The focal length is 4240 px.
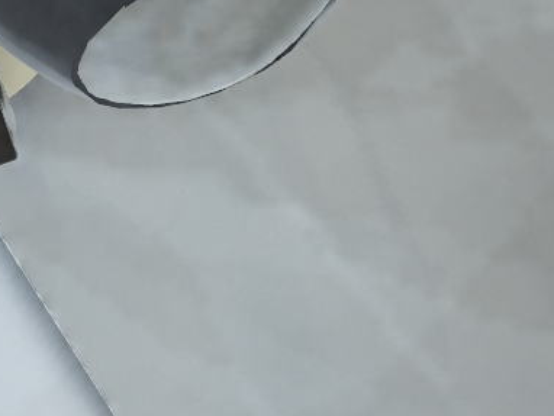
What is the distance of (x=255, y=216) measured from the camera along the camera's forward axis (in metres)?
1.379

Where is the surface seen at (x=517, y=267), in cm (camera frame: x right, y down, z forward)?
(7.7, 1.9, 136.4)

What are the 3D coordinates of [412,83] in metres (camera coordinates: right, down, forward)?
(0.044, -0.041, 1.389)

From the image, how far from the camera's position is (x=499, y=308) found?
1.360 metres

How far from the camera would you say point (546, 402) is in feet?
4.421

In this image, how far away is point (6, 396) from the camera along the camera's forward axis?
1.377 meters

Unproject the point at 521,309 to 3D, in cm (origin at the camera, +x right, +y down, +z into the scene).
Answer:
(7.8, 3.3, 135.9)

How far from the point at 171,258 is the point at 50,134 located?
6.1 centimetres

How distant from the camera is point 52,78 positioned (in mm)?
1070

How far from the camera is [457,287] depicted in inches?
53.68

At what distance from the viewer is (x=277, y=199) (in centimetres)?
138.0

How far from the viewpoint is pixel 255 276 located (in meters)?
1.372

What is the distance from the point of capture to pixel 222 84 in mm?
1074
